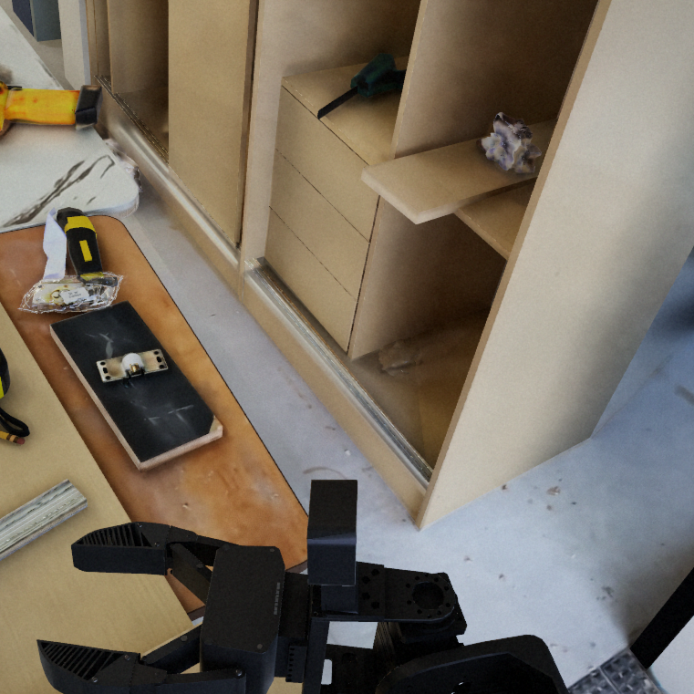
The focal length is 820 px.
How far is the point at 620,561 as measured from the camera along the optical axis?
1832mm

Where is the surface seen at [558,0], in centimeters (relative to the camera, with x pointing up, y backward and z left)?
(65.9, -156.6, -40.2)

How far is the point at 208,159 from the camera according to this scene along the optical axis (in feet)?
7.20

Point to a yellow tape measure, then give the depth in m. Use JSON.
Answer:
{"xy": [2, 364], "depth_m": 0.886}

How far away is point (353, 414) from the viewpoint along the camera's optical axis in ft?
6.31

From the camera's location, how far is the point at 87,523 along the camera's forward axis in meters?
0.81

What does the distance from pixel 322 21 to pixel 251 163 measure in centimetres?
36.4

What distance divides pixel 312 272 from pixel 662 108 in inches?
37.33

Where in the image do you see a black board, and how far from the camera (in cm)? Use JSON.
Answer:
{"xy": [151, 424], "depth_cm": 91.5}

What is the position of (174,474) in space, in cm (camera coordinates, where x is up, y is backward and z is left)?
(-14.0, -90.0, 18.8)

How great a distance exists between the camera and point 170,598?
2.514 feet

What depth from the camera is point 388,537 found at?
179.0 centimetres

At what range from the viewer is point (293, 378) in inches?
82.29

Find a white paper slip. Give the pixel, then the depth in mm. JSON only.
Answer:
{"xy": [54, 266], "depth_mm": 1085}

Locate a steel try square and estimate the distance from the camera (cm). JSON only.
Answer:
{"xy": [65, 496], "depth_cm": 81.5}

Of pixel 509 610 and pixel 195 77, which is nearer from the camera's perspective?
pixel 509 610

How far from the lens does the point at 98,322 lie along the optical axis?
3.312ft

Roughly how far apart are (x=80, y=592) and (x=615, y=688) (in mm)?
1241

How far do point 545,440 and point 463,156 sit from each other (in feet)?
2.32

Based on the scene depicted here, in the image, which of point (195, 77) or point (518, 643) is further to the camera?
point (195, 77)

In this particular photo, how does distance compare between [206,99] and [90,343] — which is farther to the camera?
[206,99]
